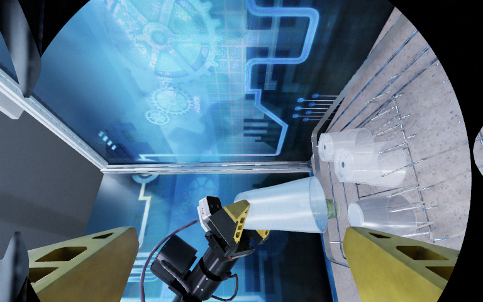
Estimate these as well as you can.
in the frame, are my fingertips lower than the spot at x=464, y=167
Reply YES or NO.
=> YES.
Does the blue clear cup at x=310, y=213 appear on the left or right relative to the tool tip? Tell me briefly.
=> Looks like right.
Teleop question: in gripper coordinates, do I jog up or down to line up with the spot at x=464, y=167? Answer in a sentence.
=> In the tool frame, pointing straight at the spot at x=464, y=167 requires the gripper to move down.
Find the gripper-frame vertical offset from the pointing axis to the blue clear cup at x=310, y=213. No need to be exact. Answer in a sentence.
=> Move 12 cm down.
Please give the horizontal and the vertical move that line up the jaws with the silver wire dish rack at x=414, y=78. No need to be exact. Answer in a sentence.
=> Move 27 cm right and 5 cm up.
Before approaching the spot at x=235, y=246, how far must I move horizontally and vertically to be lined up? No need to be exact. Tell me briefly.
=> 1 cm left and 20 cm down, roughly.
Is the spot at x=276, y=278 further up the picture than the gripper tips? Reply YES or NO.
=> NO.
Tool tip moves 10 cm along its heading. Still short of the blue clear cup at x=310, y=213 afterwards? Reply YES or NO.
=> YES
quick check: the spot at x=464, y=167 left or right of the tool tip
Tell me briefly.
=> Easy: right.
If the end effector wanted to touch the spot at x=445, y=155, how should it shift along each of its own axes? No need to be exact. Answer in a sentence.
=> It's 30 cm right, 6 cm down and 22 cm forward in the gripper's frame.
